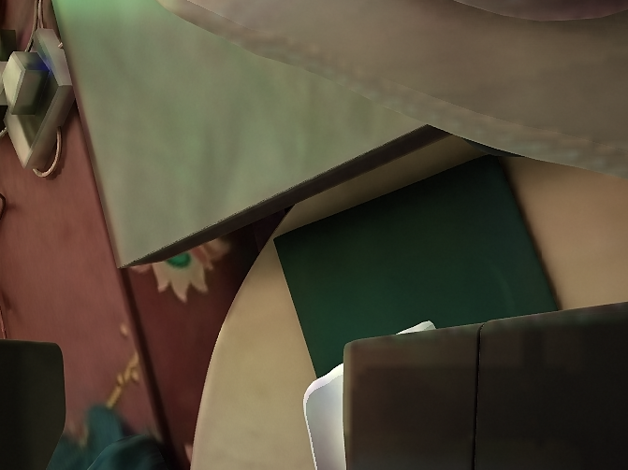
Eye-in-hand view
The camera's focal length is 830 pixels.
[request] How far from the camera would you say the point at x=13, y=193 is?
[reply] 1068 mm
[request] What's the distance between the point at x=366, y=73 and the point at x=47, y=282?
[reply] 945 mm
[request] From the camera, how far is the point at x=373, y=5?
[reply] 140 mm
[request] Camera-to-point at x=366, y=73 range?
[reply] 148 mm
